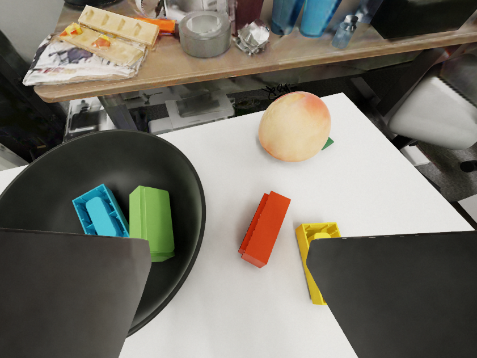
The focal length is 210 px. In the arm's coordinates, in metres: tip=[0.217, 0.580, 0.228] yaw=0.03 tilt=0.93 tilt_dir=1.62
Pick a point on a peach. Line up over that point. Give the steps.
Peach: pixel (301, 139)
Where the gripper would land: (222, 276)
Error right in the image ≈ 0.077 m
Error up in the image ≈ 0.114 m
Image right, in the arm's axes = (cos(yaw), sin(yaw)) = (cos(0.03), sin(0.03)) = (1.000, 0.030)
Image up, in the arm's axes = (-sin(yaw), cos(yaw)) = (-0.030, 1.000)
Move = error right × image right + error up × image up = 0.077 × (1.000, 0.030) + 0.114 × (-0.030, 1.000) = (0.074, 0.116) m
New position = tip + move = (0.217, 0.580) + (0.074, 0.116) = (0.291, 0.696) m
Distance to move = √(0.074² + 0.116²) = 0.138 m
Lined up to begin with (within 0.02 m)? 0.138 ≥ 0.02, so no
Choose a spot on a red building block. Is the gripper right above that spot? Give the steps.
Red building block: pixel (272, 221)
Where the gripper would land: (222, 276)
Error right in the image ≈ 0.044 m
Error up in the image ≈ 0.042 m
Image right, in the arm's axes = (cos(yaw), sin(yaw)) = (cos(0.03), sin(0.03)) = (1.000, 0.030)
Image up, in the arm's axes = (-sin(yaw), cos(yaw)) = (-0.030, 1.000)
Move = error right × image right + error up × image up = 0.044 × (1.000, 0.030) + 0.042 × (-0.030, 1.000) = (0.043, 0.043) m
New position = tip + move = (0.217, 0.580) + (0.043, 0.043) = (0.260, 0.623) m
Distance to move = √(0.043² + 0.043²) = 0.061 m
Lined up (within 0.02 m)? 0.061 ≥ 0.02, so no
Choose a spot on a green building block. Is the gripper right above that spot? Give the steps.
Green building block: pixel (148, 211)
Where the gripper would land: (222, 276)
Error right in the image ≈ -0.063 m
Error up in the image ≈ 0.048 m
Image right, in the arm's axes = (cos(yaw), sin(yaw)) = (cos(0.03), sin(0.03)) = (1.000, 0.030)
Image up, in the arm's axes = (-sin(yaw), cos(yaw)) = (-0.030, 1.000)
Move = error right × image right + error up × image up = -0.063 × (1.000, 0.030) + 0.048 × (-0.030, 1.000) = (-0.064, 0.046) m
New position = tip + move = (0.217, 0.580) + (-0.064, 0.046) = (0.153, 0.626) m
Distance to move = √((-0.064)² + 0.046²) = 0.079 m
Lined up (within 0.02 m)? 0.079 ≥ 0.02, so no
